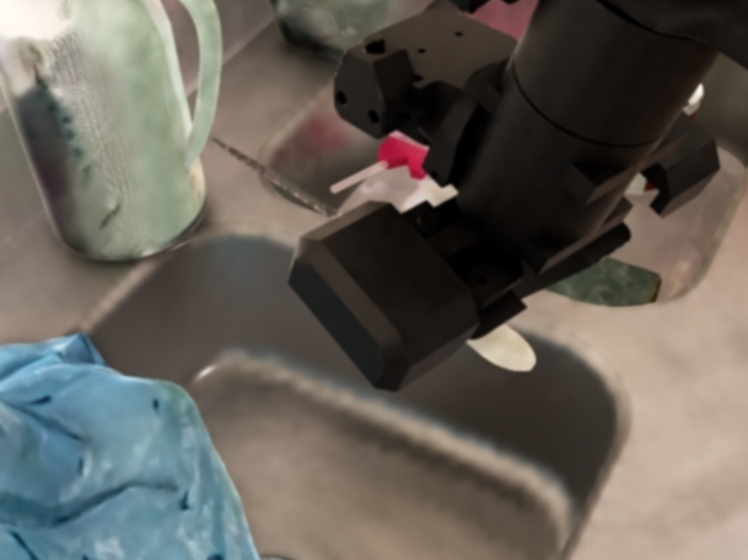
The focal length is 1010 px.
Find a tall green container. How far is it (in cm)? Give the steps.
Position in the image: (79, 130)
Opposite edges: (8, 106), (220, 61)
Apparent span = sqrt((220 - 8)^2 + (106 - 61)^2) = 217 px
True span ≈ 13.6 cm
Depth = focal length * true span / apparent span = 1010 * 13.6 / 217 = 63.3 cm
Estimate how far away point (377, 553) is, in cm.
67.8
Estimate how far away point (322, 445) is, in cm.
74.5
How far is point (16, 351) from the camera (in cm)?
63.2
